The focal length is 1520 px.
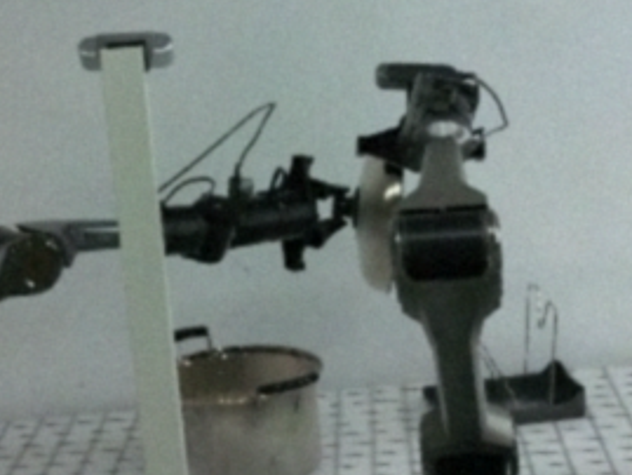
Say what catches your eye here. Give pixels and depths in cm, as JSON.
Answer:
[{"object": "black rack", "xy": [534, 403], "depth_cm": 207.8}]

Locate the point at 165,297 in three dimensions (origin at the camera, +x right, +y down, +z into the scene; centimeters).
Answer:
(-14.2, 5.6, 143.6)

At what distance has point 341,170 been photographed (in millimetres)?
2137

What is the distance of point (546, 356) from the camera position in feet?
7.251

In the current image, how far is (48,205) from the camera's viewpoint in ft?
6.981

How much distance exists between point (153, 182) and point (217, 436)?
502mm

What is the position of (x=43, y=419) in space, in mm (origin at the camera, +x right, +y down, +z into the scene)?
(-391, 260, 2188)

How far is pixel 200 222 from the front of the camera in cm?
172.2

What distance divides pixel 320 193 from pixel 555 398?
0.479m

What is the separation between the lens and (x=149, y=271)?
1.430 meters

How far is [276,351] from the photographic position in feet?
6.574

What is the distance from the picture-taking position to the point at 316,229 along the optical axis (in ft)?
6.170

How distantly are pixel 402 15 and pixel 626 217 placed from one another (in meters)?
0.431

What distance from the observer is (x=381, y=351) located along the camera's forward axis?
219.7 cm

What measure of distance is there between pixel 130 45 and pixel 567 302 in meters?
0.996
